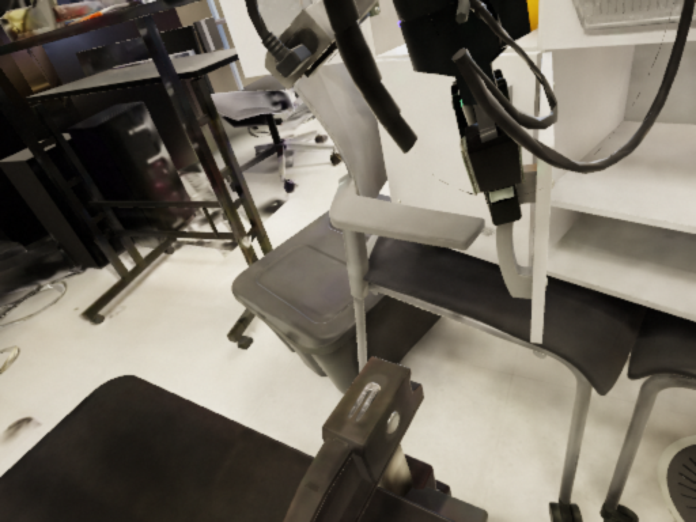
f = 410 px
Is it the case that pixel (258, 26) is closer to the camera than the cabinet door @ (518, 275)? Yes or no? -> Yes.
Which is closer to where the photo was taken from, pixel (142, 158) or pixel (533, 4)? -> Pixel (533, 4).
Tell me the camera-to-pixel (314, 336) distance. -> 917 millimetres.
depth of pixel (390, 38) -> 605 millimetres.
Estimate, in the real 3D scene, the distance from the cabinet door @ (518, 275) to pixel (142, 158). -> 1873 millimetres.
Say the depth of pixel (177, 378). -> 1283 millimetres.
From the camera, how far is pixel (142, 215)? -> 1830 millimetres.
